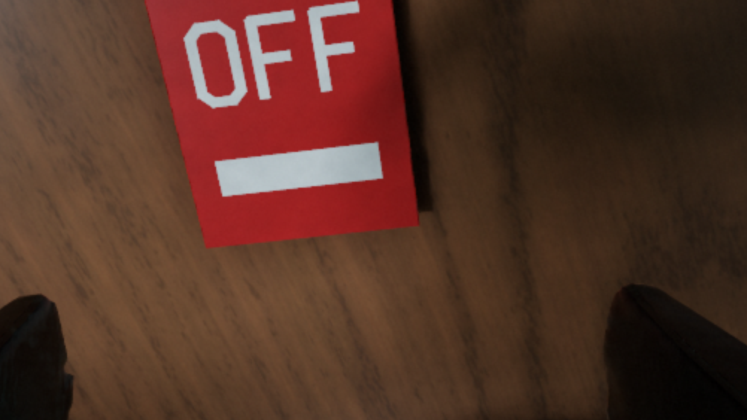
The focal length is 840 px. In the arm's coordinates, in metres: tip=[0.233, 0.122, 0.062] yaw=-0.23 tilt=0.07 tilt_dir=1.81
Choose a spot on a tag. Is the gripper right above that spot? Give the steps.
Tag: pixel (316, 118)
Spot straight below the gripper: (338, 83)
Gap right in the image ~ -0.004 m
Gap up in the image ~ -0.008 m
Image right, in the arm's axes = (cos(yaw), sin(yaw)) = (cos(-0.23), sin(-0.23)) = (0.974, -0.228)
Image up, in the arm's axes = (-sin(yaw), cos(yaw)) = (0.228, 0.974)
Move = gap right * image right + gap up * image up = -0.004 * (0.974, -0.228) + (-0.008) * (0.228, 0.974) = (-0.006, -0.007) m
Target = tip + move = (0.233, 0.122) + (-0.006, -0.007) = (0.227, 0.115) m
Length of the move = sqrt((-0.006)**2 + (-0.007)**2) = 0.009 m
Lined up (within 0.02 m)? 0.009 < 0.02, so yes
